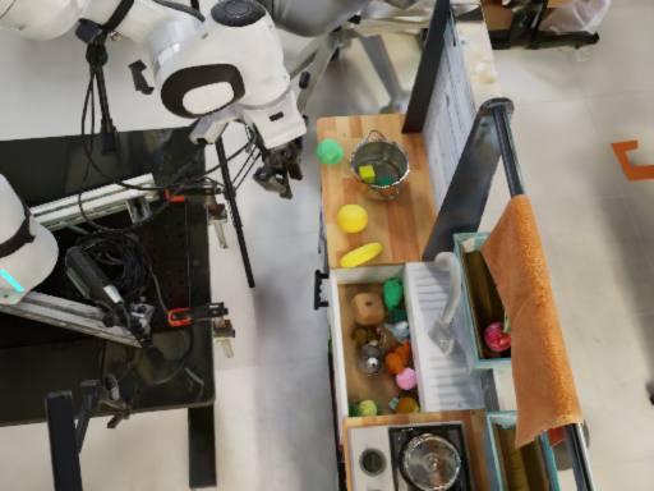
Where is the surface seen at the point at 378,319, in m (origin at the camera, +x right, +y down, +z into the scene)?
(0.110, 0.156, 1.600)

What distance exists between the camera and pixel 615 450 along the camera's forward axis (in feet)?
6.587

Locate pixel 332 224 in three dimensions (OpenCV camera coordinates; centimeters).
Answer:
(1.3, -4.6, 165.1)

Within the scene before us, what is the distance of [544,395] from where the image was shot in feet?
3.236

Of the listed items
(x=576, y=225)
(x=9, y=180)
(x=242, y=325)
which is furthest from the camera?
(x=576, y=225)

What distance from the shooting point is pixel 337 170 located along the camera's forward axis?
1.719 metres

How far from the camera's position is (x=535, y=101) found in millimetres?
2573

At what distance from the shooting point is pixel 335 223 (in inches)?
65.08

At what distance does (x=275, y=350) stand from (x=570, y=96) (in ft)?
4.440

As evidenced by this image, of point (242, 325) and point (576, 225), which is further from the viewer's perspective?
point (576, 225)

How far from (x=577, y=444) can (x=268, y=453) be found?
1.191 meters

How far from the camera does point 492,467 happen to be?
1.300m

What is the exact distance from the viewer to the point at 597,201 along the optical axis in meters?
2.385

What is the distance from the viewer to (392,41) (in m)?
2.686

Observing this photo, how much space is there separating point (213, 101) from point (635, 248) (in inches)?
67.29

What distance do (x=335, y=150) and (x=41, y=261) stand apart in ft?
2.195

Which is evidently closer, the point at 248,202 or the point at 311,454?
the point at 311,454
